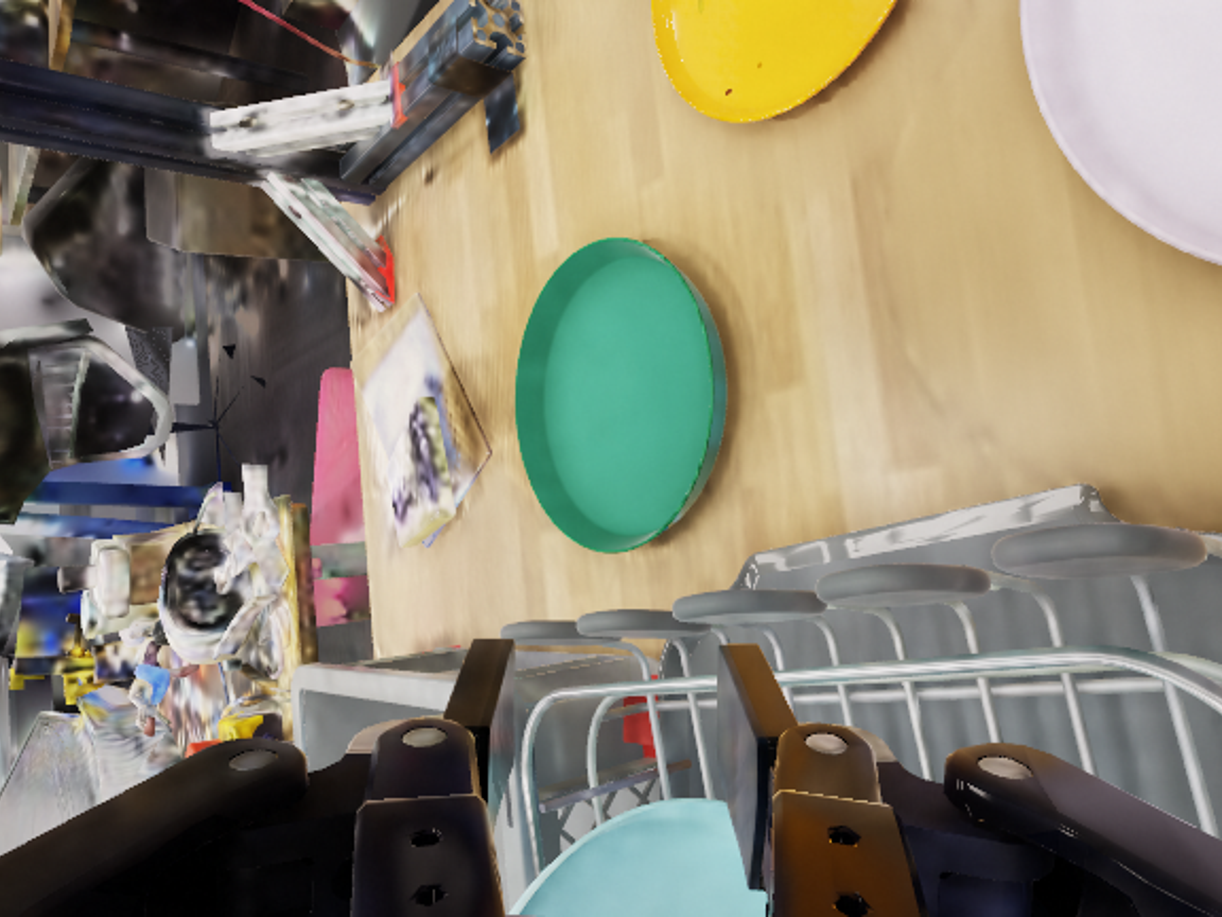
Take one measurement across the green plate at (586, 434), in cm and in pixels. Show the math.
Actual size ≈ 18.3 cm
Edges: (621, 237), (621, 551)
Apparent size = 551 - 237 = 314 px
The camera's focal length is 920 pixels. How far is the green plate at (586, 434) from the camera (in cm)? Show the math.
Distance = focal length * actual size / apparent size = 920 * 18.3 / 314 = 53.6 cm
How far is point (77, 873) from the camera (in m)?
0.080
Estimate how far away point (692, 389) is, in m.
0.505
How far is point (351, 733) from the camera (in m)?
0.680
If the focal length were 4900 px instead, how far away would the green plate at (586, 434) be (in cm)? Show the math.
Distance = focal length * actual size / apparent size = 4900 * 18.3 / 314 = 285.6 cm
